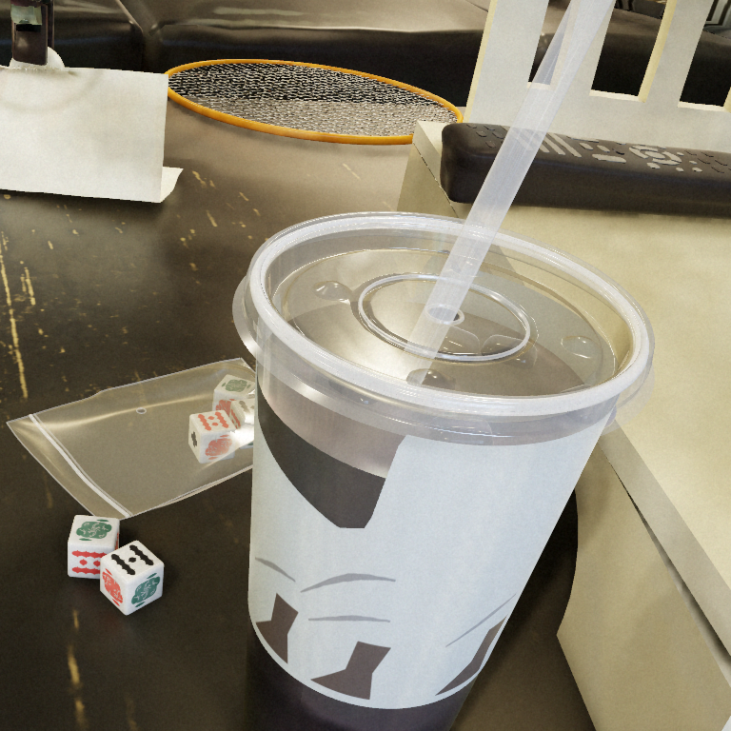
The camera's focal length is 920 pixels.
From the viewpoint of this photo, the white die at (x=136, y=585) is 30.7 centimetres away.
A grasp on the white die at (x=136, y=585) requires a jaw opening of about 2.4 centimetres.
In this photo, of the small clear bag at (x=102, y=438) and the drinking straw at (x=564, y=60), the one closer to the camera is the drinking straw.
